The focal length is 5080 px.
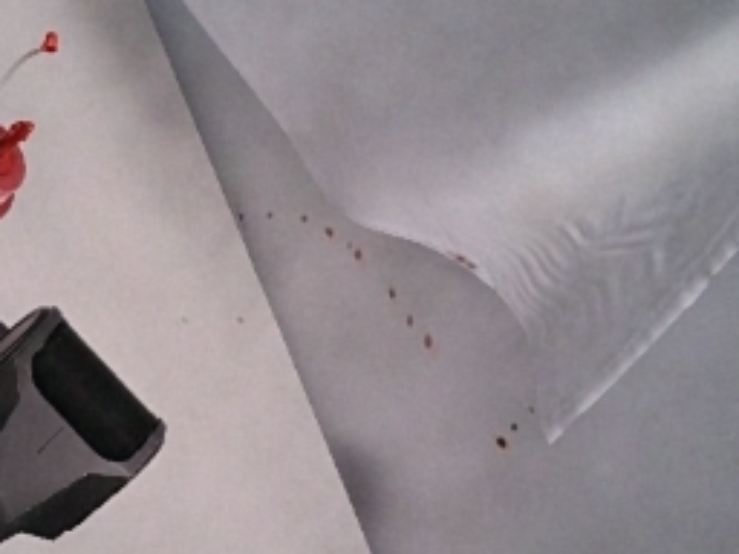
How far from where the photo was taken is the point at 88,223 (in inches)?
133.41

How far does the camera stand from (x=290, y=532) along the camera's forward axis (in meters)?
3.382

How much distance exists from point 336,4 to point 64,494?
718 millimetres

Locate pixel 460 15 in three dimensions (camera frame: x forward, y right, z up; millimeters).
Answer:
(3230, 58, 166)

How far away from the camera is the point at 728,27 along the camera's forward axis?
3.095 m

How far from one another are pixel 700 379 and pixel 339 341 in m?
0.319

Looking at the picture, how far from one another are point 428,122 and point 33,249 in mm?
287

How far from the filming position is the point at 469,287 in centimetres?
332.3

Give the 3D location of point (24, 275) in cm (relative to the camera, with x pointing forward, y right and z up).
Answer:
(332.3, -22.6, 0.1)

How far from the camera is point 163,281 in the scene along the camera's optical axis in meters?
3.413

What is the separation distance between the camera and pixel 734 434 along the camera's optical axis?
3205mm

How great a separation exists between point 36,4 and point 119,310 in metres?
0.234

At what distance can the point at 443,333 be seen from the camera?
3349 mm

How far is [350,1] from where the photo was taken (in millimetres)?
3293

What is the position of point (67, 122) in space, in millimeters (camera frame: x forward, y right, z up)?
(3422, -204, 104)

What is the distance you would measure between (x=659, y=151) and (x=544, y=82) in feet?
0.282

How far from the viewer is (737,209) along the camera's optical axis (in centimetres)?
311.8
